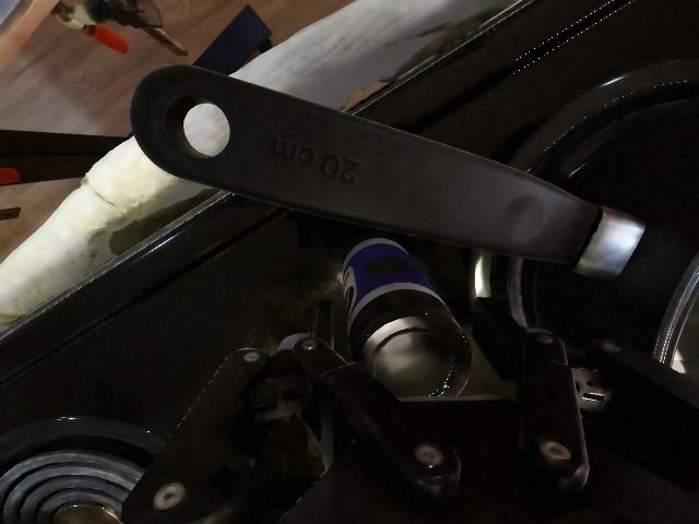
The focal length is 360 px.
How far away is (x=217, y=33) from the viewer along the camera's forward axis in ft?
3.202

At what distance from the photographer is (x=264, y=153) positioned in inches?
3.95

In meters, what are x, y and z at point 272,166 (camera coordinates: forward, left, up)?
(0.102, 0.022, 0.027)

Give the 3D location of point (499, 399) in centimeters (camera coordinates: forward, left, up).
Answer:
(9.8, -4.1, -3.8)

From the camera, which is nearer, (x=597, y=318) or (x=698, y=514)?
(x=698, y=514)

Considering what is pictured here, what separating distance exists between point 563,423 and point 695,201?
111mm

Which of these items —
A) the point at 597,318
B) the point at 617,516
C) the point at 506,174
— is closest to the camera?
the point at 617,516

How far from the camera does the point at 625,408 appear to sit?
0.118 meters

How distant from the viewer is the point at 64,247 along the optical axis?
0.927ft

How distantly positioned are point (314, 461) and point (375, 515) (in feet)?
0.780

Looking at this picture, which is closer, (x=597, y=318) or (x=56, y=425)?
(x=597, y=318)

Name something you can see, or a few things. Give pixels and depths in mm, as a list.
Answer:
- spice bottle [374,275]: 162 mm
- black saucepan [638,207]: 150 mm

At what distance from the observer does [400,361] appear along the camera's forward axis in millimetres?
127

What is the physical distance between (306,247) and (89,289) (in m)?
0.137

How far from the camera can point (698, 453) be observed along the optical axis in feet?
0.268

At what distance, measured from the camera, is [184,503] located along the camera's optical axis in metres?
0.065

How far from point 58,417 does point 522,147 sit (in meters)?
0.359

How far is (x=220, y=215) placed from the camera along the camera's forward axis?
0.210 m
